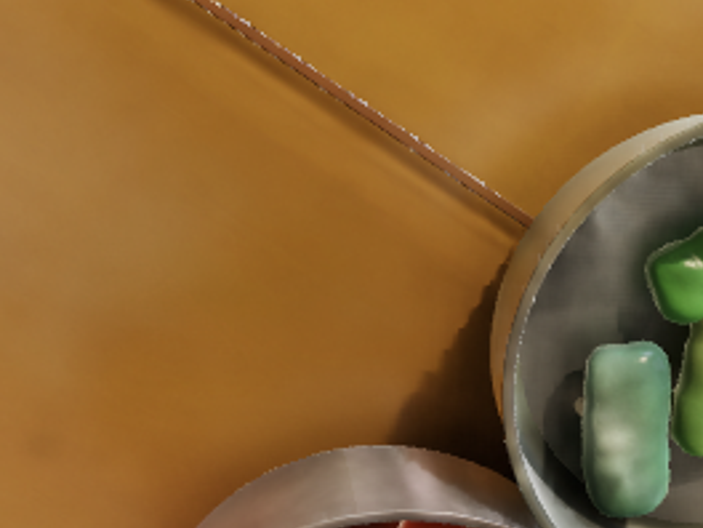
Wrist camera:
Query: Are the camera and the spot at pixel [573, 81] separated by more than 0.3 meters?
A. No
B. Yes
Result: A
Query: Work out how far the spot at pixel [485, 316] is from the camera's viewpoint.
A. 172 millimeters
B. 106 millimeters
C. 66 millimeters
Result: A
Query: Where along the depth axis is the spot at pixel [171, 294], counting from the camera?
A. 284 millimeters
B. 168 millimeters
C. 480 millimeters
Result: B
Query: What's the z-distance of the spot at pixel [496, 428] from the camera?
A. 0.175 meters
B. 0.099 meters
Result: A
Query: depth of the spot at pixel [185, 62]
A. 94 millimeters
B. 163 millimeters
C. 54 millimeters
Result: B
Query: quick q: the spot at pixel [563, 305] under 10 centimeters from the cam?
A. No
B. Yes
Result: A
